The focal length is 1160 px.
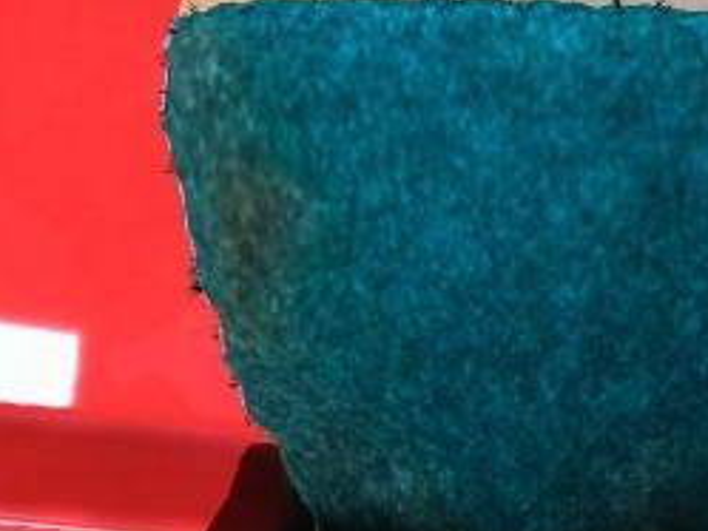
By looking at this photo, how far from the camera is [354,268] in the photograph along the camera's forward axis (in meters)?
0.081

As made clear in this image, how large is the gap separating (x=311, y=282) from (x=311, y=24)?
0.061 feet

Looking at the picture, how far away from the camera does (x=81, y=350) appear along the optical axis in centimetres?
20.4

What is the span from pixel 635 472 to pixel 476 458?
0.041 ft

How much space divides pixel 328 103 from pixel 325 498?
0.035 meters

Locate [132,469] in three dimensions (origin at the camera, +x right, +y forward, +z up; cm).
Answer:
(-3.9, 20.6, -3.6)

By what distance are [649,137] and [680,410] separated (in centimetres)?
2.3

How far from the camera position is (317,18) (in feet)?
0.239

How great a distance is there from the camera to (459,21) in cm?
7.1

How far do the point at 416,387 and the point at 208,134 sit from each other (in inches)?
0.96

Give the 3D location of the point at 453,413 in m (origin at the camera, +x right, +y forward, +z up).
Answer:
(0.008, 0.087, -0.011)

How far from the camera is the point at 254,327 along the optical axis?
3.31 inches

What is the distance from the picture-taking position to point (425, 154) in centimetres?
7.6

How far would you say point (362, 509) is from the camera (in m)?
0.094

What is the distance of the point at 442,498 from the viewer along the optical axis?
0.301 ft

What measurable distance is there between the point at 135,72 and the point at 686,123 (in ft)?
0.411

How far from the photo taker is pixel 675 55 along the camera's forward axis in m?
0.070

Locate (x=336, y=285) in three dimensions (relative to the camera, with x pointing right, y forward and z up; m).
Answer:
(-0.001, 0.081, -0.001)
